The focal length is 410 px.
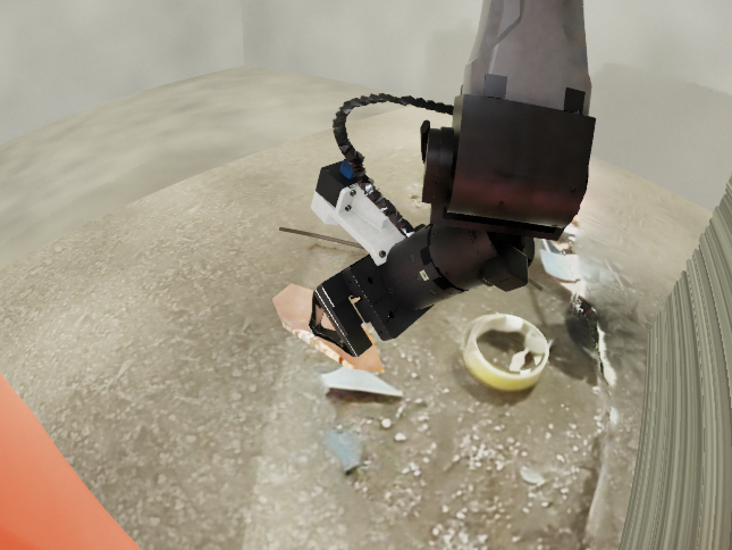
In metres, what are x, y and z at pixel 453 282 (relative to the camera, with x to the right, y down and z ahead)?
(0.059, 0.005, 0.276)

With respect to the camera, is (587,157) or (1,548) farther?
(587,157)

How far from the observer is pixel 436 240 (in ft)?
0.895

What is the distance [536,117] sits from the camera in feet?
0.558

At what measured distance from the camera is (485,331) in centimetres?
43.7

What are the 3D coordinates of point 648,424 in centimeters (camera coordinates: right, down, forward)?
(28.0, 14.7, 32.1)

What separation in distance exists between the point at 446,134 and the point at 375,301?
0.488 ft

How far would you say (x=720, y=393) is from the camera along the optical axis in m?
0.208

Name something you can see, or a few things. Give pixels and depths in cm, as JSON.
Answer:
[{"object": "tape roll", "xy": [496, 322], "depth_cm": 43.3}]

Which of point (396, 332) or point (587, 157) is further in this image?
point (396, 332)

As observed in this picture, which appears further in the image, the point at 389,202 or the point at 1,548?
the point at 389,202

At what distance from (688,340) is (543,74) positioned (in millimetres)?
304

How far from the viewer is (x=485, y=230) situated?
0.234 meters

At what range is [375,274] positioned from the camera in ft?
1.035

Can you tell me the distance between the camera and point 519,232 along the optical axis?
0.754 ft

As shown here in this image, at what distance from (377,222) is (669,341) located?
0.331m

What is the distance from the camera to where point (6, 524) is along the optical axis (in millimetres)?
66

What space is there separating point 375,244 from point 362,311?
53 millimetres
